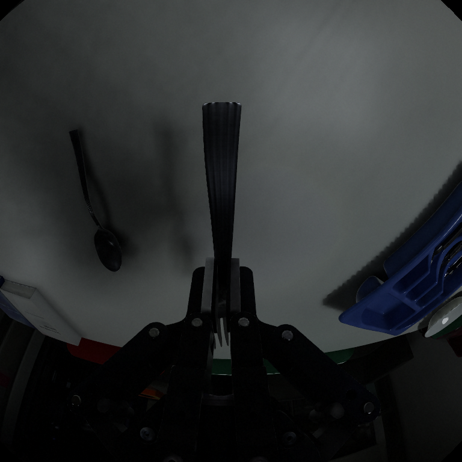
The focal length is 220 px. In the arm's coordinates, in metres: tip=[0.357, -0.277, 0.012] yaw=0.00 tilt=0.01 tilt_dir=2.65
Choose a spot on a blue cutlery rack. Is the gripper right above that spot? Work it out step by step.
Blue cutlery rack: at (407, 275)
Going straight down, the gripper lands at: (227, 190)
Offset right in the image ≈ 0.286 m
Offset up in the image ≈ -0.116 m
Image right, in the arm's axes = (cos(yaw), sin(yaw)) = (cos(0.00), sin(0.00)) = (1.000, 0.000)
Image up, in the arm's axes = (-sin(yaw), cos(yaw)) = (0.000, 1.000)
Move = offset right × image right + offset up × image up = 0.286 × (1.000, 0.000) + (-0.116) × (0.000, 1.000) = (0.286, -0.116) m
Goal = tip + move = (0.357, -0.277) + (0.286, -0.116) = (0.643, -0.393) m
Length of the move = √(0.286² + (-0.116)²) = 0.309 m
Lined up (within 0.02 m)? 0.309 ≥ 0.02, so no
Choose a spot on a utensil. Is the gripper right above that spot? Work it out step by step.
Utensil: at (459, 228)
Going straight down, the gripper lands at: (227, 190)
Offset right in the image ≈ 0.390 m
Offset up in the image ≈ -0.031 m
Image right, in the arm's axes = (cos(yaw), sin(yaw)) = (cos(0.00), sin(0.00)) = (1.000, 0.000)
Image up, in the arm's axes = (-sin(yaw), cos(yaw)) = (0.000, 1.000)
Move = offset right × image right + offset up × image up = 0.390 × (1.000, 0.000) + (-0.031) × (0.000, 1.000) = (0.390, -0.031) m
Goal = tip + move = (0.357, -0.277) + (0.390, -0.031) = (0.747, -0.308) m
Length of the move = √(0.390² + (-0.031)²) = 0.391 m
Lined up (within 0.02 m)? 0.391 ≥ 0.02, so no
